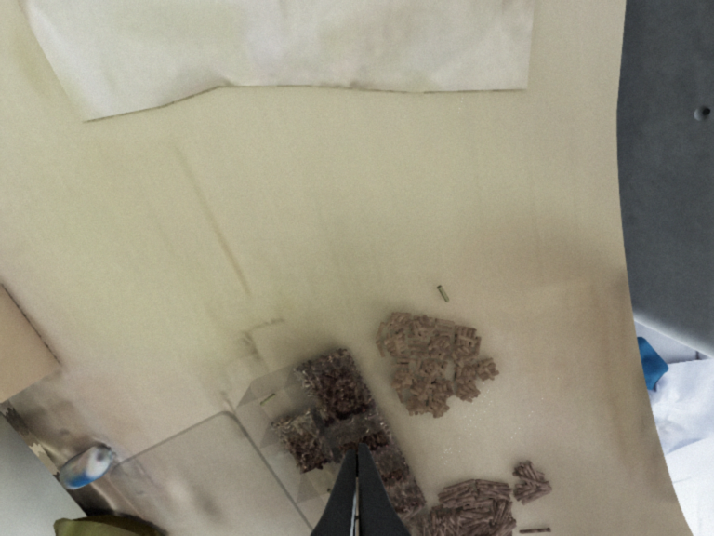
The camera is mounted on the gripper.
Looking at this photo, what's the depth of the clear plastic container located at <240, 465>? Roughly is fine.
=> 6 in
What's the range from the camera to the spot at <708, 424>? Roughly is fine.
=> 17 in
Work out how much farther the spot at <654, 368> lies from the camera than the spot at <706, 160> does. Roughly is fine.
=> 8 in
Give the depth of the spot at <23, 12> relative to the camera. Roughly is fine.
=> 4 in
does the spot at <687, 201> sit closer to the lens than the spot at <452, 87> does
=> no
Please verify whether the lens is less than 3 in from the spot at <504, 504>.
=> no
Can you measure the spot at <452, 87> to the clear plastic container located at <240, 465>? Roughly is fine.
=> 8 in
